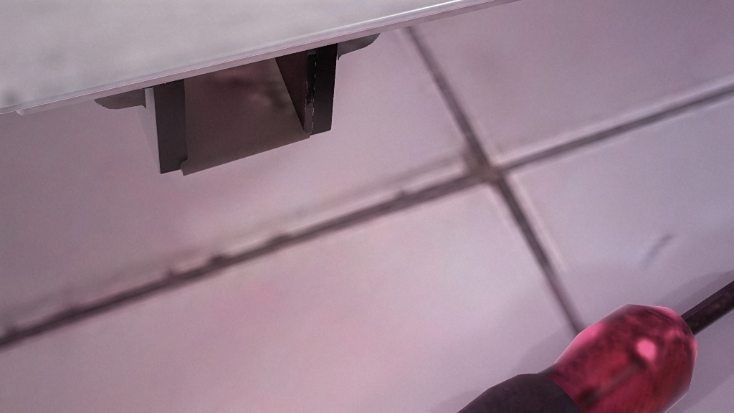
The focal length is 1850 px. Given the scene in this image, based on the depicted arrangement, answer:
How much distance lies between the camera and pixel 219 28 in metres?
0.22

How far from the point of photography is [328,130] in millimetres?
426

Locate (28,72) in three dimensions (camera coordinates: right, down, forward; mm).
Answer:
(-40, -16, 219)

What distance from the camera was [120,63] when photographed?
22.1 cm

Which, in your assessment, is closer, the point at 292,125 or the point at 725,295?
the point at 292,125

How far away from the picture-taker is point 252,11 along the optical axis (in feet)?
0.74

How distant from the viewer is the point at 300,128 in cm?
42.2

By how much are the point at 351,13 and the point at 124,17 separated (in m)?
0.03

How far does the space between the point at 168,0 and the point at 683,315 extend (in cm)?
28.1

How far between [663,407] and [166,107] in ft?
0.50

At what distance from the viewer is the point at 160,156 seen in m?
0.41

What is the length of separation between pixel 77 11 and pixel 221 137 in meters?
0.20

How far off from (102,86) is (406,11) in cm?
3.8

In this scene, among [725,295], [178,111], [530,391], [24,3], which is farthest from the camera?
[725,295]

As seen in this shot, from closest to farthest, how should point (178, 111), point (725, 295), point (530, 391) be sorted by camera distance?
point (178, 111), point (530, 391), point (725, 295)

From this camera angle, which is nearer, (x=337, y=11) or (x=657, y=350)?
(x=337, y=11)

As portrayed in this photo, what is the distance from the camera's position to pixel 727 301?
48.2cm

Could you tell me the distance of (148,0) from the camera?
22.3 centimetres

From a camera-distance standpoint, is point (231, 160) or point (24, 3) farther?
point (231, 160)

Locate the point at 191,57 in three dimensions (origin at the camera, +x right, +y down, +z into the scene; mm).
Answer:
(-21, -18, 223)

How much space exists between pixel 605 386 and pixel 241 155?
109 millimetres

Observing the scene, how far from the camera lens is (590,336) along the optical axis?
1.518ft

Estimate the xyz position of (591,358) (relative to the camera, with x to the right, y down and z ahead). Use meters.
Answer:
(0.056, 0.038, 0.457)
